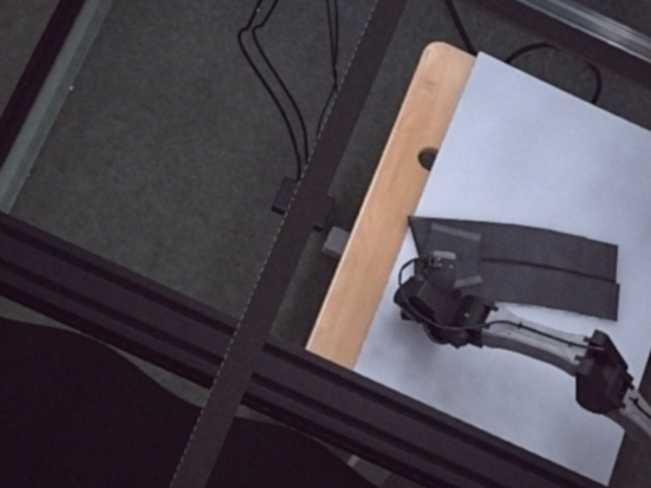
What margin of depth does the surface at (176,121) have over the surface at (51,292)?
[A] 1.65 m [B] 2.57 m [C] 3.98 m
[B]
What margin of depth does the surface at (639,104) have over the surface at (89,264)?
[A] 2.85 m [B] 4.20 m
[A]
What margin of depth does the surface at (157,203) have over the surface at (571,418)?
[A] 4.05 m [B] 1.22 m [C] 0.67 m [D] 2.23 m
[C]
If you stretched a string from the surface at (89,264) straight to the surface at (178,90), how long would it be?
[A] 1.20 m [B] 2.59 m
[B]
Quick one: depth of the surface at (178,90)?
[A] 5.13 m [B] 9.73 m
[A]
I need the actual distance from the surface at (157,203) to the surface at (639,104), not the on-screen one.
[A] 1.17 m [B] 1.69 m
[A]
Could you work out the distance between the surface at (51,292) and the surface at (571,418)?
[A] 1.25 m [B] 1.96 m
[B]
